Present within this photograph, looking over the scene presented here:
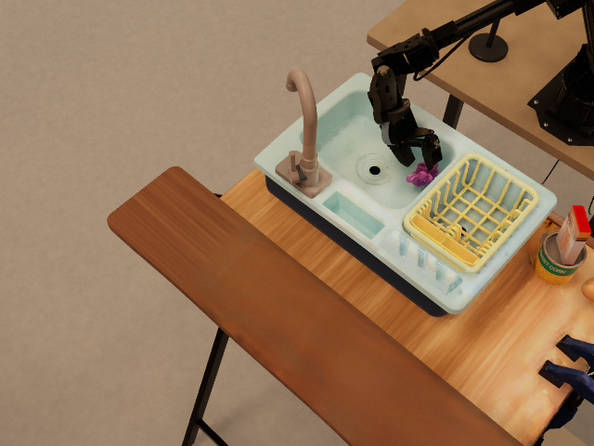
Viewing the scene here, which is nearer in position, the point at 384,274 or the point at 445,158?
the point at 384,274

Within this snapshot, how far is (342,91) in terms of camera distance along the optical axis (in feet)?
3.631

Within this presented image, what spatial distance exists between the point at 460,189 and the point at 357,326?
328mm

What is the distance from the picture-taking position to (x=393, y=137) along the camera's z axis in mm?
1001

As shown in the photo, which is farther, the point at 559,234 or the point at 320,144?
the point at 320,144

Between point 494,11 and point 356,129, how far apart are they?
302 millimetres

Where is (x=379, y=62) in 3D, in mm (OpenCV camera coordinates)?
(118, -230, 963)

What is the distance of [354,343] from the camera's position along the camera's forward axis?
2.800 ft

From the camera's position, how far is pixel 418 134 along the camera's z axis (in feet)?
3.294

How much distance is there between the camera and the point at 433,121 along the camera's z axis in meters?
1.072

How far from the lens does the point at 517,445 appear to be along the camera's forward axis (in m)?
0.785

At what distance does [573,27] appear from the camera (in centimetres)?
134.6

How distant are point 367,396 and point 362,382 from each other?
18 mm

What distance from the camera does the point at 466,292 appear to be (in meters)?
0.907

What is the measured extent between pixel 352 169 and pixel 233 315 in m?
0.347

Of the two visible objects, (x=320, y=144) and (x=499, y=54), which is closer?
(x=320, y=144)

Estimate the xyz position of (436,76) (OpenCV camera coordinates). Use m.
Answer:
(0.265, -0.277, 1.272)
